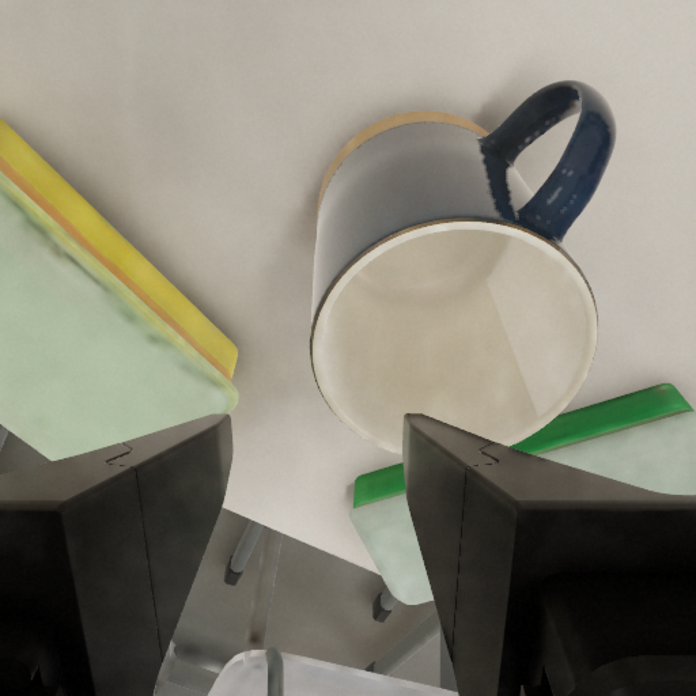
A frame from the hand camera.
How far apart are point 114,585 and point 158,522 in real space, point to point in millimeters? Answer in a sentence.
I'd say 15mm.
Camera distance of point 95,283 in millimeters? Answer in a sentence.
That's 245mm.
What's the camera's distance to point 114,585 in millimeters? Answer in a sentence.
The depth is 96mm.
From the camera, how far is point 16,354 in millimeters? Tell me briefly.
259mm.
